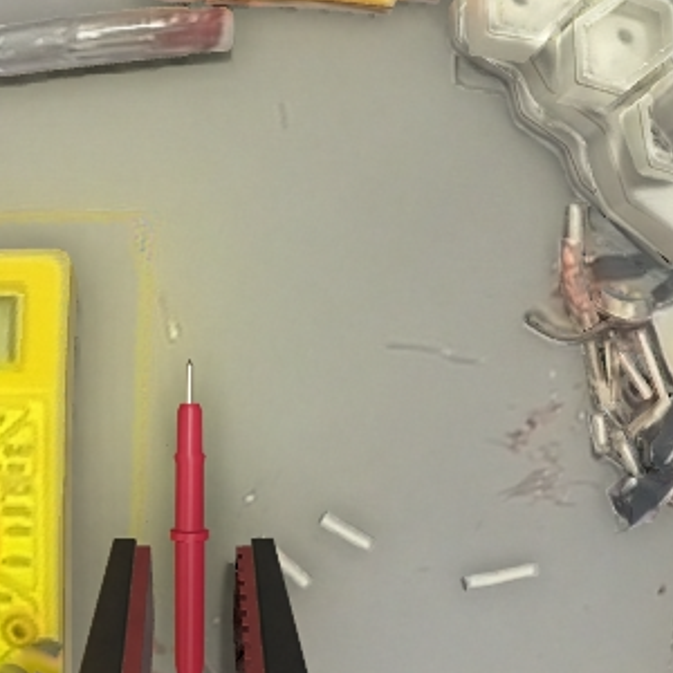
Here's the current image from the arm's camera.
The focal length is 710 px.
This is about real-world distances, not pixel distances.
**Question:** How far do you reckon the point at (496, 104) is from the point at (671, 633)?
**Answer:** That's roughly 6.8 inches.

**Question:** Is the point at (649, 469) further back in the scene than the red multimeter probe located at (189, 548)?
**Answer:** yes

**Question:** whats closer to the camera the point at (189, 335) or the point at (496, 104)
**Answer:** The point at (189, 335), it seems.

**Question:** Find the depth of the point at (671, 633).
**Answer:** 8.1 inches or so.

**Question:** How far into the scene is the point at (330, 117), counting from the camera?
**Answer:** It's roughly 7.5 inches from the lens.

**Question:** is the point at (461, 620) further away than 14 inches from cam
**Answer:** no

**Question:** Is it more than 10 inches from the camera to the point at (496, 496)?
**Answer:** no

